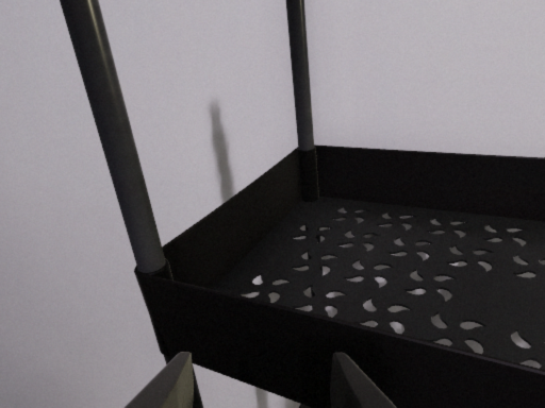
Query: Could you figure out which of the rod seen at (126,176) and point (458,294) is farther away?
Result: Point (458,294)
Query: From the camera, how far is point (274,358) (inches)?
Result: 6.6 in
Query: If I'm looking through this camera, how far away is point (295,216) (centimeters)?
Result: 31.7 cm
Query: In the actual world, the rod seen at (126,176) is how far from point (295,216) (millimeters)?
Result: 171 mm
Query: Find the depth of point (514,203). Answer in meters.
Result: 0.274 m
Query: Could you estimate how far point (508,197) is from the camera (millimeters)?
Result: 274 mm
